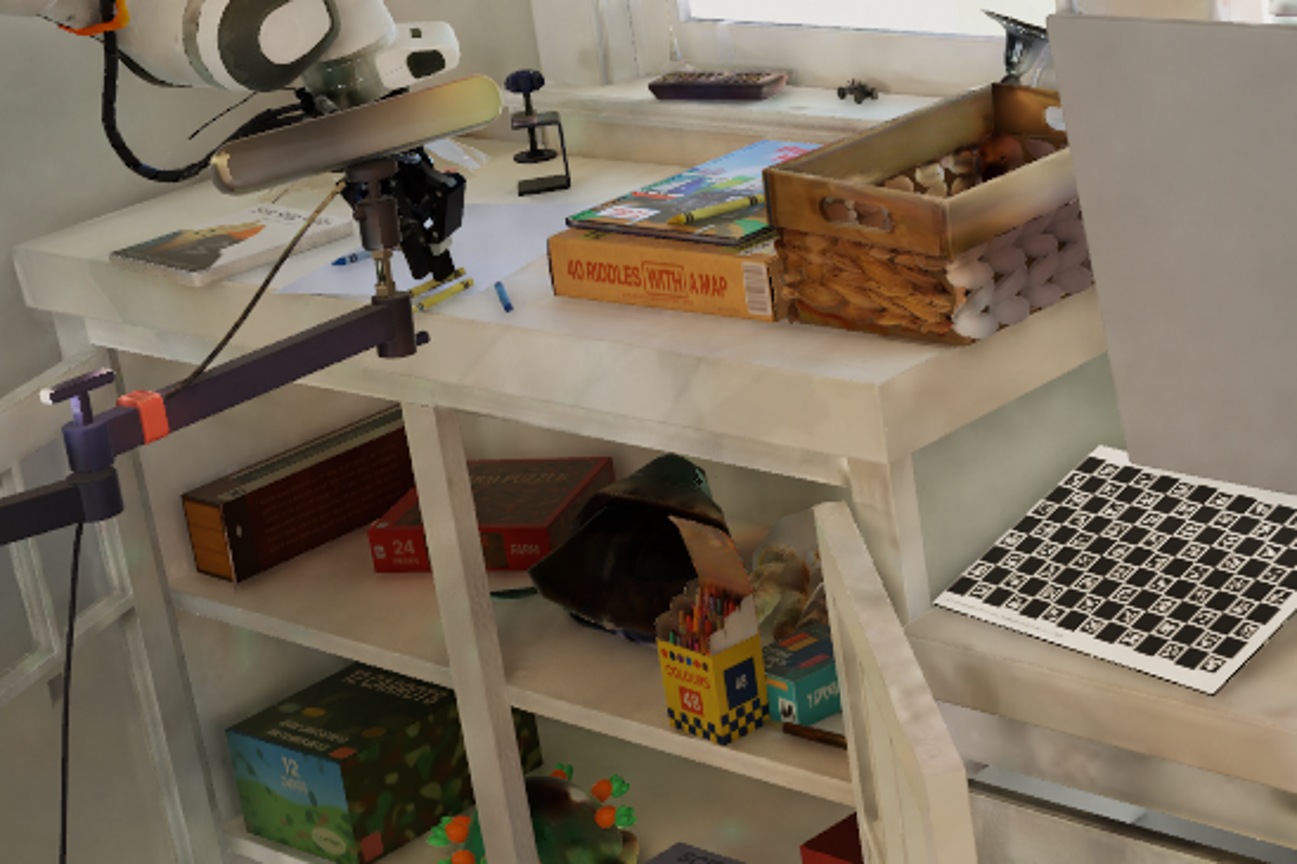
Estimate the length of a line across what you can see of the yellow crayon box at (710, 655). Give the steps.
Actual size ≈ 19.6 cm
Opposite edges: (693, 520), (722, 745)
Size in pixels = √((722 − 693)² + (745 − 520)²) = 227 px
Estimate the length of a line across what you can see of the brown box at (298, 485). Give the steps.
Actual size ≈ 11.0 cm
Opposite edges: (284, 452), (322, 544)
Size in pixels = √((322 − 284)² + (544 − 452)²) = 100 px
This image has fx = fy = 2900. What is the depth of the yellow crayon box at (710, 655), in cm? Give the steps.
Depth = focal length × actual size ÷ size in pixels = 2900 × 19.6 ÷ 227 = 250.4 cm
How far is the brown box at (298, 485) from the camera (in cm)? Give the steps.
Depth = focal length × actual size ÷ size in pixels = 2900 × 11.0 ÷ 100 = 319.0 cm
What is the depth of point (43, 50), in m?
2.930
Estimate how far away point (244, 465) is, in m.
3.124
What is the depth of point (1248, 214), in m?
2.089
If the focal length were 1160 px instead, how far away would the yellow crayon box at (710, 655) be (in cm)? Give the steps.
Depth = focal length × actual size ÷ size in pixels = 1160 × 19.6 ÷ 227 = 100.2 cm
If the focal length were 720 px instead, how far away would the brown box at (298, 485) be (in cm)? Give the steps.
Depth = focal length × actual size ÷ size in pixels = 720 × 11.0 ÷ 100 = 79.2 cm
